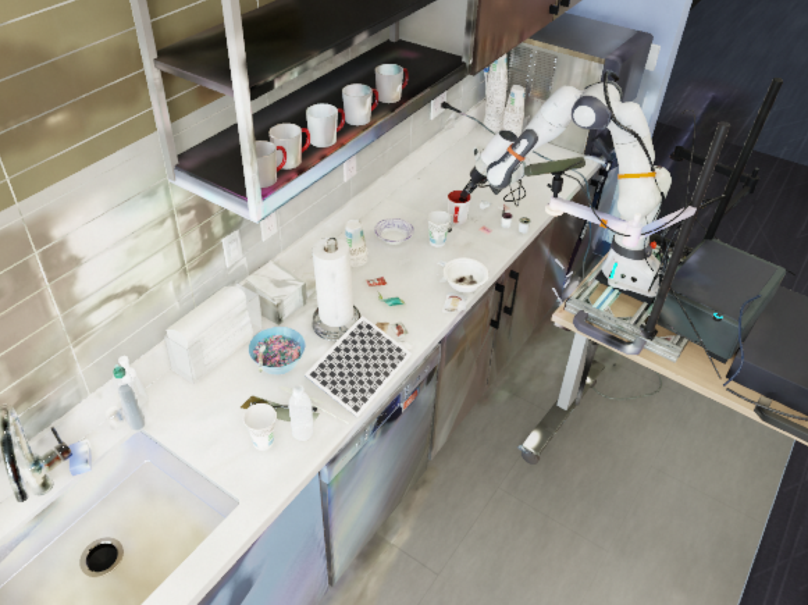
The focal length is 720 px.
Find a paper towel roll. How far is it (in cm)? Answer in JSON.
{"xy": [328, 289], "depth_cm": 221.6}
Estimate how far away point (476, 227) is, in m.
2.792
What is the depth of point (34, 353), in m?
1.794
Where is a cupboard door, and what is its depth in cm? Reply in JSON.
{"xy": [561, 249], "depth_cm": 326.3}
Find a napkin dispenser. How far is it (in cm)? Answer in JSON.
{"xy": [292, 294], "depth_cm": 236.9}
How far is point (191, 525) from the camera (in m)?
2.007
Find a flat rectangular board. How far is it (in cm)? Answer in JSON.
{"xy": [378, 353], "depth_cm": 223.7}
